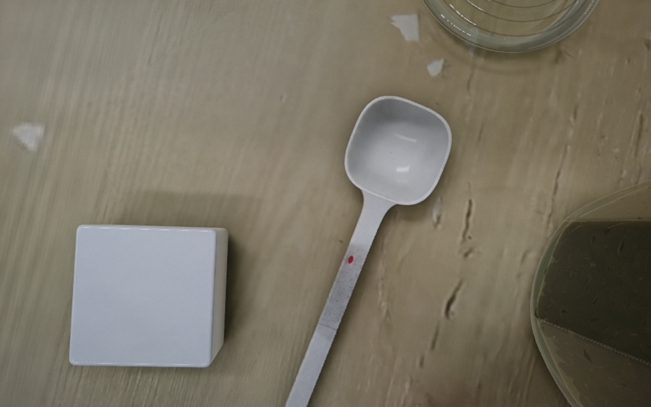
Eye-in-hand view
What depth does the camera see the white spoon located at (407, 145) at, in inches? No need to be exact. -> 8 inches.
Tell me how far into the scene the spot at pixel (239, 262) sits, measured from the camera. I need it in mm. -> 208 millimetres.
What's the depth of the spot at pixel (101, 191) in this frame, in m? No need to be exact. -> Roughly 0.21 metres.
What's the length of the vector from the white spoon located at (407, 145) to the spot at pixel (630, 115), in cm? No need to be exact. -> approx 12 centimetres
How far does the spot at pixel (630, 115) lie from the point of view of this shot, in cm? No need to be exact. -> The camera is 22 centimetres from the spot at pixel (630, 115).
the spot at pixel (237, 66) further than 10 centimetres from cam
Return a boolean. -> True
